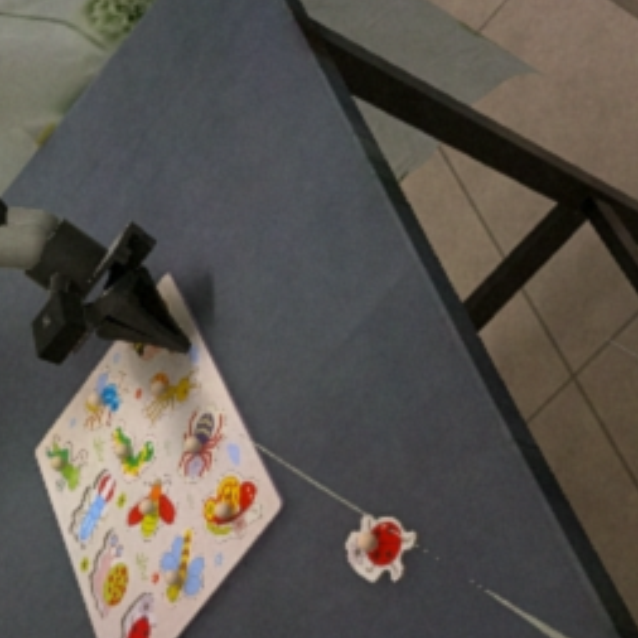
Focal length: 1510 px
depth check: the spot at pixel column 180, row 553 beyond the spot at pixel column 84, row 107?
A: Yes
B: No

B

Which is closer to the camera if you compare the insect knob puzzle board at pixel column 117, row 593 and the spot at pixel column 467, row 182?
A: the spot at pixel column 467, row 182
B: the insect knob puzzle board at pixel column 117, row 593

B

What's the distance to the spot at pixel column 407, row 271 from the camera position?
A: 2.4 m
B: 1.1 m
C: 0.5 m
D: 0.2 m

B

Depth to the spot at pixel column 518, row 160, please.
A: 3.5 m
B: 1.7 m

B

Quick one: depth of the spot at pixel column 147, row 311?
A: 1.3 m
B: 2.0 m

A

Depth to the spot at pixel column 286, row 170, please.
A: 2.2 m
B: 1.2 m

B

How distant is the spot at pixel column 147, row 311 from the insect knob puzzle board at pixel column 117, row 593?
A: 0.1 m
B: 0.2 m

B

